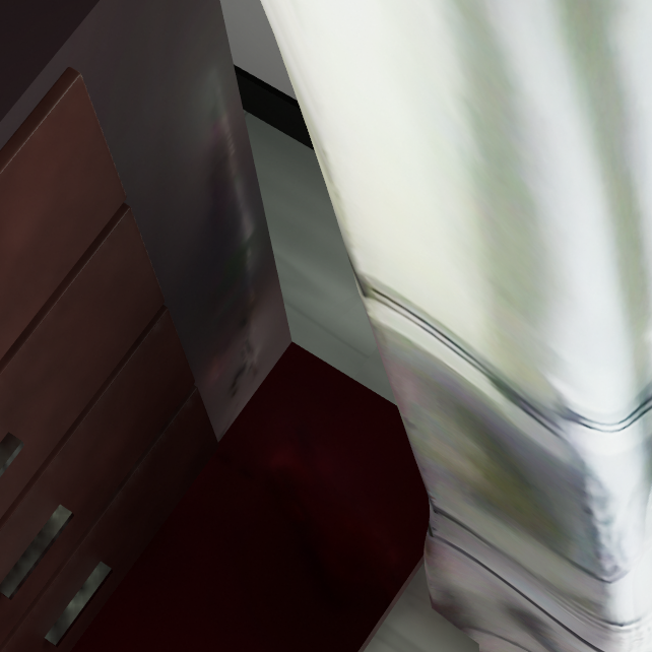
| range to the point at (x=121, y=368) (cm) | 191 |
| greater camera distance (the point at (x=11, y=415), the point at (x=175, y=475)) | point at (x=175, y=475) |
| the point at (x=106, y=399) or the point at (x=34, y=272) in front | point at (x=34, y=272) |
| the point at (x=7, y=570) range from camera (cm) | 193 |
